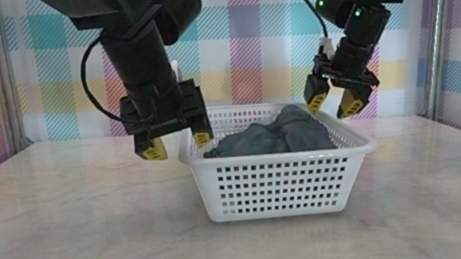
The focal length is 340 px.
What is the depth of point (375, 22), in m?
0.51
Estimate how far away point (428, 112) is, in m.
1.02
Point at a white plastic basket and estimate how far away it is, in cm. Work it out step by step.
Location: (219, 210)
Edges: (190, 166), (364, 154)
Apparent span = sqrt((364 - 190)^2 + (166 - 154)^2) = 174 px
True span ≈ 22.4 cm
Distance from the camera = focal length * true span / apparent span = 340 * 22.4 / 174 = 43.8 cm
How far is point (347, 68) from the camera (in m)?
0.56
